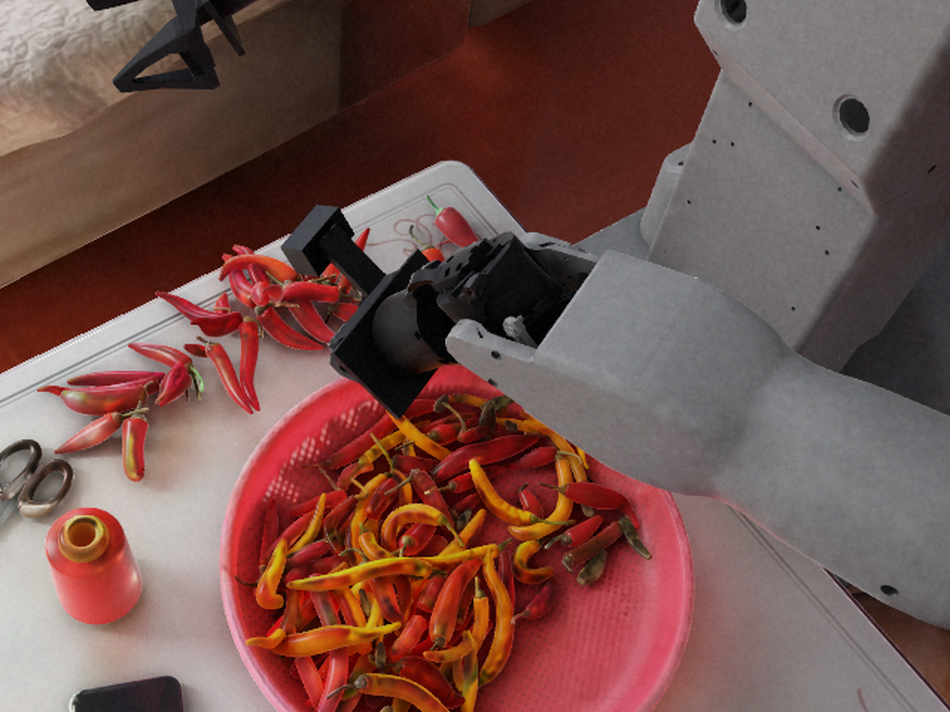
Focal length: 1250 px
[request] will need to grip the red thread spool, how wide is it
(a) 197 mm (b) 58 mm (c) 32 mm (d) 107 mm
[reply] (b) 58 mm
[request] What is the distance between the camera and the red thread spool?
(a) 455 mm (b) 235 mm (c) 881 mm
[reply] (c) 881 mm
[request] Depth estimate for the yellow chili near [390, 529], please.
(a) 429 mm (b) 1489 mm (c) 649 mm (d) 983 mm
[reply] (d) 983 mm
